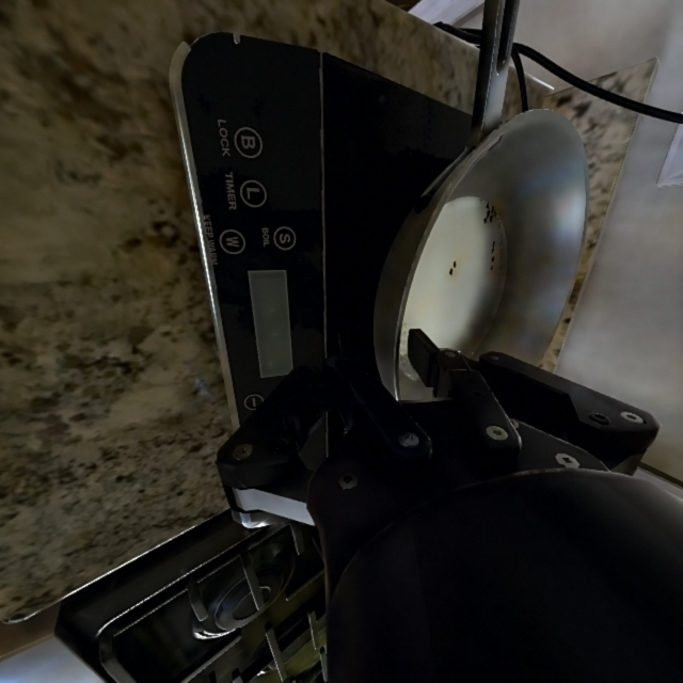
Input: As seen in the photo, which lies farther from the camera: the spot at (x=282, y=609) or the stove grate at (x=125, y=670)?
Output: spot at (x=282, y=609)
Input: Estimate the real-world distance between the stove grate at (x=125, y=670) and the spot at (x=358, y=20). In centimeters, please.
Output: 57.4
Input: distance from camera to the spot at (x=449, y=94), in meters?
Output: 0.258
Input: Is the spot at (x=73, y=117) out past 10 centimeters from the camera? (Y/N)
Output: Y.
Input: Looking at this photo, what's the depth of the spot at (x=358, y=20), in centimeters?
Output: 19.3
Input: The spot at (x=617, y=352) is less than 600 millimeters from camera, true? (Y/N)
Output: Y.
